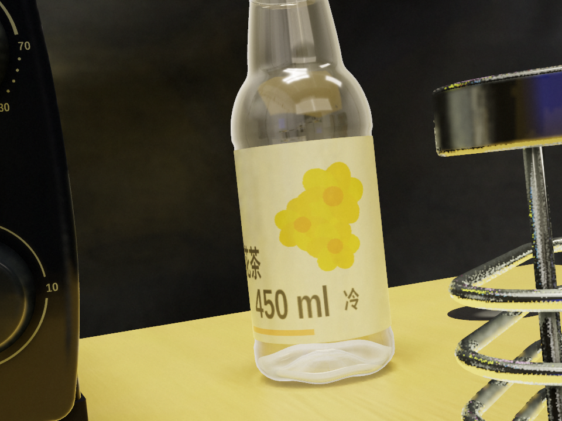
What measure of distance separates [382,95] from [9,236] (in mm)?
612

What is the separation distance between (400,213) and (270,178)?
18.48 inches

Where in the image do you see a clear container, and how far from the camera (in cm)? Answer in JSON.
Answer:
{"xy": [280, 152], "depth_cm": 37.3}

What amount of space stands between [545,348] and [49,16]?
59.9 cm

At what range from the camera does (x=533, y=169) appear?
120mm

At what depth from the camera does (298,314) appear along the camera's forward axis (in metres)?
0.376

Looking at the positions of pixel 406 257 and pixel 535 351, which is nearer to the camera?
pixel 535 351

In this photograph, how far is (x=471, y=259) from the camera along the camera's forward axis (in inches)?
32.27

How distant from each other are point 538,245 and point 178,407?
0.898 ft

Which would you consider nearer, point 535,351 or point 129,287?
point 535,351

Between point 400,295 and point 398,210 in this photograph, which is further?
point 398,210

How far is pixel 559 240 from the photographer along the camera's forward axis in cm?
18.4

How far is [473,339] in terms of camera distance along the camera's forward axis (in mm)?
142

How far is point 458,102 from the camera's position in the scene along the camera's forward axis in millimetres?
125

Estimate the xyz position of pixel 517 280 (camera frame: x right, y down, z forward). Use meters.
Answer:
(0.168, 0.050, 0.628)

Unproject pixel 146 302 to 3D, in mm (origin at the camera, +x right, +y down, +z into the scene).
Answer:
(-121, 83, 786)

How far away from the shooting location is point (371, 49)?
2.737 ft

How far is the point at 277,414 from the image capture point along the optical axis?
1.129ft
